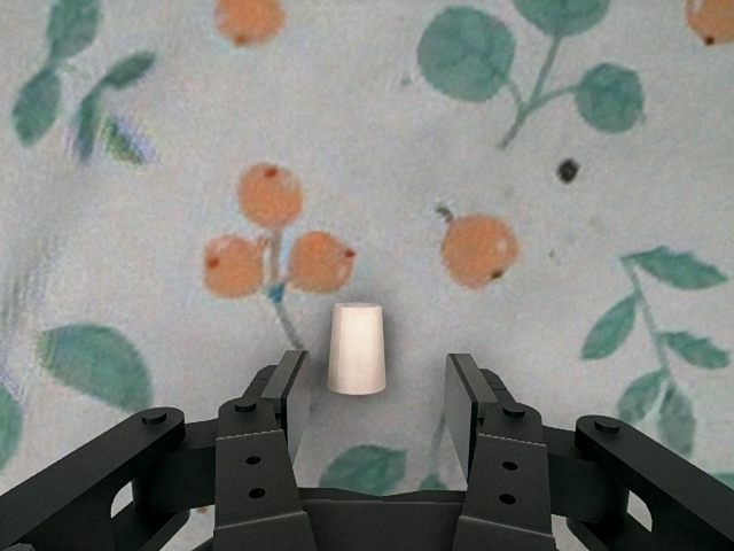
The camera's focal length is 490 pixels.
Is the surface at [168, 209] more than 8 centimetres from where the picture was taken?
Yes
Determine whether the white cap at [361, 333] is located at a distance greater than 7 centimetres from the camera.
Yes
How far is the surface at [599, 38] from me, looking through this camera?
About 15.9 centimetres
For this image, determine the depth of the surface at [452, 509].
About 7.9 centimetres
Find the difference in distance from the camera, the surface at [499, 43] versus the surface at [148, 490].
About 5.8 centimetres
